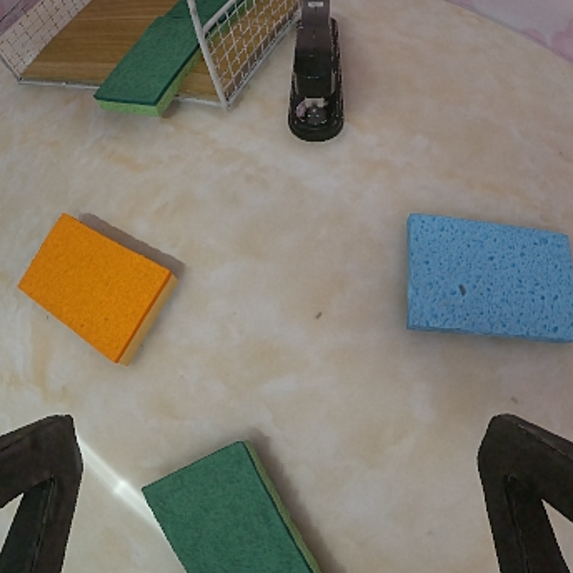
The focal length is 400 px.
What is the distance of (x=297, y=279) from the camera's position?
256 millimetres

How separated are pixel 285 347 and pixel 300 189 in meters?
0.11

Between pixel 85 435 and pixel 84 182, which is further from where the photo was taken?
pixel 84 182

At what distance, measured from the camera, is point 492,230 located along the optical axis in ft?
0.78

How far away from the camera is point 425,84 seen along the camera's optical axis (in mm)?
300

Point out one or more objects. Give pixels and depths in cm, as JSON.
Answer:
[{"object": "orange cleaning sponge", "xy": [105, 313], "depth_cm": 24.4}, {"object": "black stapler", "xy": [322, 54], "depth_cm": 23.8}, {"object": "blue cleaning sponge", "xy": [507, 280], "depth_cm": 22.7}, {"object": "green cleaning sponge", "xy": [225, 510], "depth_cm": 19.8}]

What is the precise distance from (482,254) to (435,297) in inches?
1.75

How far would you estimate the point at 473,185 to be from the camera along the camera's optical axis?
0.27m

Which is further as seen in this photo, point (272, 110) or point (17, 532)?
point (272, 110)

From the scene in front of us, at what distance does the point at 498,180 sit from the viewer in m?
0.27

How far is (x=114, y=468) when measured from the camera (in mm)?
230

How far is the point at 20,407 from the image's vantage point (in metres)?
0.25

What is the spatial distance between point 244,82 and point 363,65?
10.4 cm

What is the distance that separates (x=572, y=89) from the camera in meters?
0.29

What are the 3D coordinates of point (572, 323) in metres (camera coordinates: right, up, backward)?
(0.183, -0.020, -0.213)

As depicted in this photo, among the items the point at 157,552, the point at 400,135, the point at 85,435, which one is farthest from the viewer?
the point at 400,135

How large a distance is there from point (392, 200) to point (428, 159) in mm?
48

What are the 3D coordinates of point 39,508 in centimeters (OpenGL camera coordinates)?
(-5.0, -4.4, -6.2)
